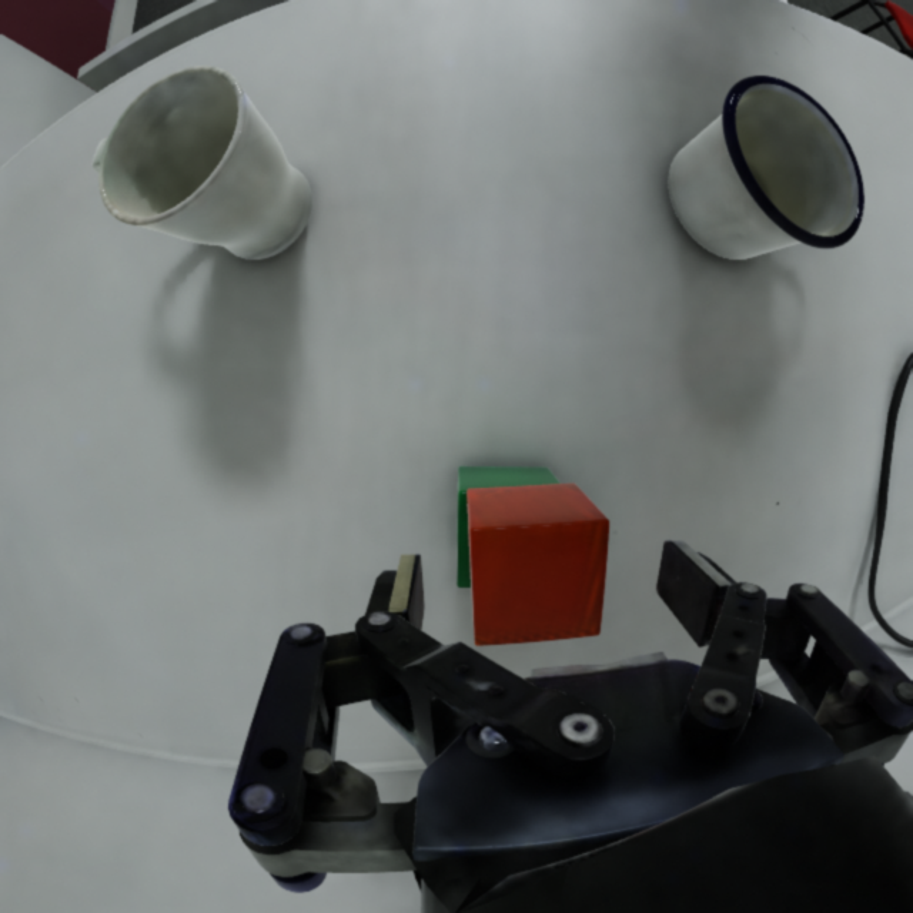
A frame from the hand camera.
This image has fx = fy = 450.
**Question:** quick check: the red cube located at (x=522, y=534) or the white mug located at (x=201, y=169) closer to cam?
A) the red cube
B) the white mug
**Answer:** A

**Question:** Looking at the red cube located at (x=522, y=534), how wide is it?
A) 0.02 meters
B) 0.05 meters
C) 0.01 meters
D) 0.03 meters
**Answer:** B

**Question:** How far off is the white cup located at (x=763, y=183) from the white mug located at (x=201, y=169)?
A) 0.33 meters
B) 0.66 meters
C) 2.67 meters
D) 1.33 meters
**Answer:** A

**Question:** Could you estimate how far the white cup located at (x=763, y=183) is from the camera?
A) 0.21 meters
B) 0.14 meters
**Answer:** A

